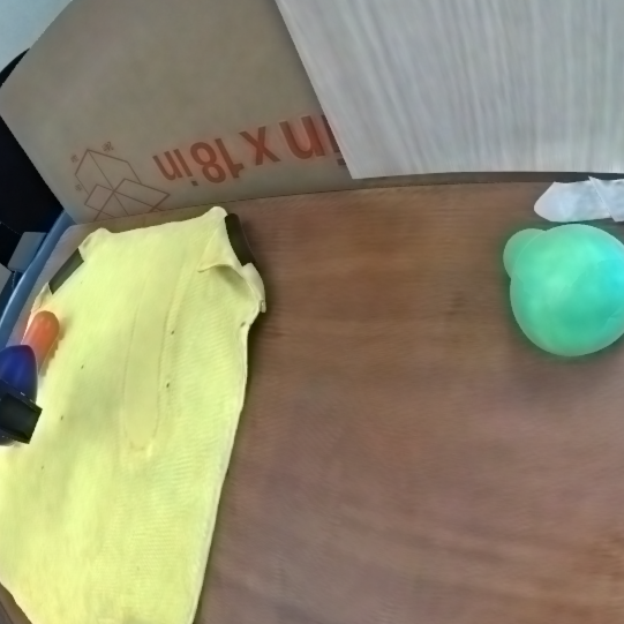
Which of the yellow cloth at pixel column 148, row 306 and the green toy at pixel column 598, row 293 is the camera farther from?
=> The yellow cloth
How do pixel column 262, row 564 and pixel column 240, row 353 compare, which is closer to the camera?
=> Pixel column 262, row 564
Of the two, pixel column 415, row 434 and pixel column 513, row 604, which one is farther back?
=> Pixel column 415, row 434
ok so pixel column 577, row 528 and pixel column 457, row 386, which one is further away from the camera in this shot
=> Pixel column 457, row 386
